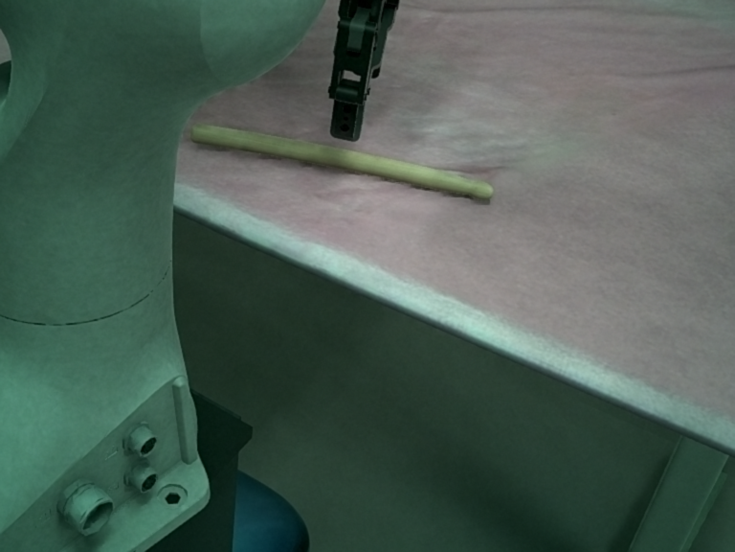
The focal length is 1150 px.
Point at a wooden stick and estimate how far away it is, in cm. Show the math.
Pixel: (389, 171)
Edge pixels: (190, 130), (493, 190)
Size in pixels = sqrt((493 - 190)^2 + (190 - 130)^2) = 309 px
Actual size ≈ 24.2 cm
Depth = focal length * actual size / size in pixels = 1150 * 24.2 / 309 = 90.1 cm
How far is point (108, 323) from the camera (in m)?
0.56
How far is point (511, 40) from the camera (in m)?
1.09
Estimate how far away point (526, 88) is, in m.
1.03
